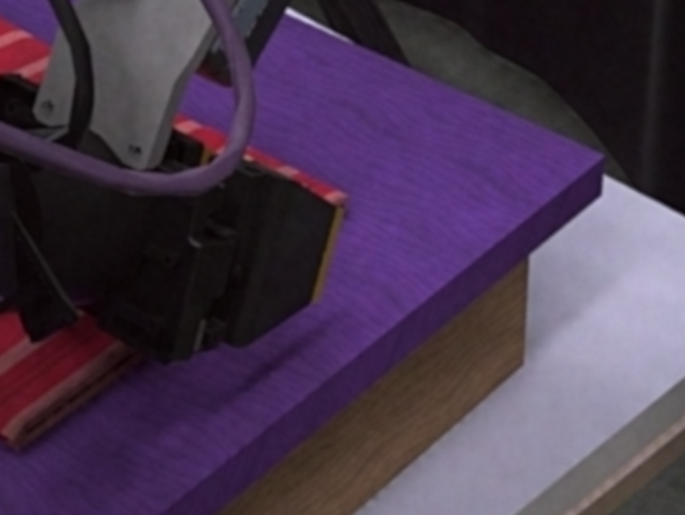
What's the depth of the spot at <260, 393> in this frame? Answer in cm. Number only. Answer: 72.2
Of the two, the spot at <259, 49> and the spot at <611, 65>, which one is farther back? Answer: spot at <611, 65>
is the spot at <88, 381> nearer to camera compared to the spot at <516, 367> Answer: yes
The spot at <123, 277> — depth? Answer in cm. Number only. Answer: 67.0
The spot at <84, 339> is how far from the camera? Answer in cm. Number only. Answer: 73.2
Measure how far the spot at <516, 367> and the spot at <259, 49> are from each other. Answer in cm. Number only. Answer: 26.4
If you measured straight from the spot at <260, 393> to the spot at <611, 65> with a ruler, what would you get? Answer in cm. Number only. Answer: 138.4
